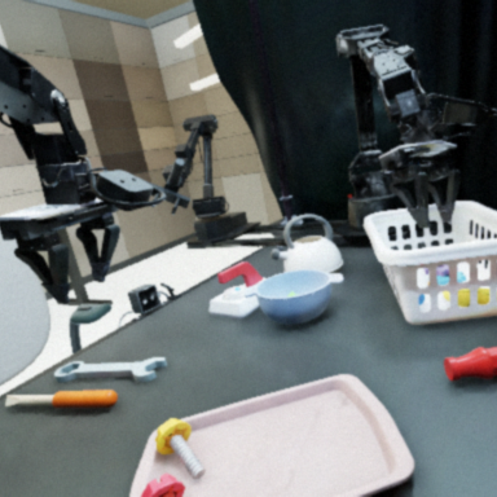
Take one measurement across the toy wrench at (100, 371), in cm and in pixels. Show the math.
Real span: about 14.0 cm
Edge pixels: (54, 374), (152, 369)
Apparent span = sqrt((152 - 54)^2 + (374 - 369)^2) = 98 px
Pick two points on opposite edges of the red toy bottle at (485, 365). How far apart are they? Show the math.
Real span: about 3.0 cm
Edge pixels: (483, 348), (488, 379)
Apparent span = sqrt((488 - 483)^2 + (379 - 348)^2) = 31 px
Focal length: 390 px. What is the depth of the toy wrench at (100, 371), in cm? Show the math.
Depth = focal length * real span / apparent span = 390 * 14.0 / 98 = 55.7 cm
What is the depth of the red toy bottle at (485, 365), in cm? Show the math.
Depth = focal length * real span / apparent span = 390 * 3.0 / 31 = 37.7 cm
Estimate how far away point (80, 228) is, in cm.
52.8
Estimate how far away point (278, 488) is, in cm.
31.2
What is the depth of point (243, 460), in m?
0.345
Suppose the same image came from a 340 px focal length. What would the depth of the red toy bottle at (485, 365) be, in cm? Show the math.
Depth = focal length * real span / apparent span = 340 * 3.0 / 31 = 32.9 cm
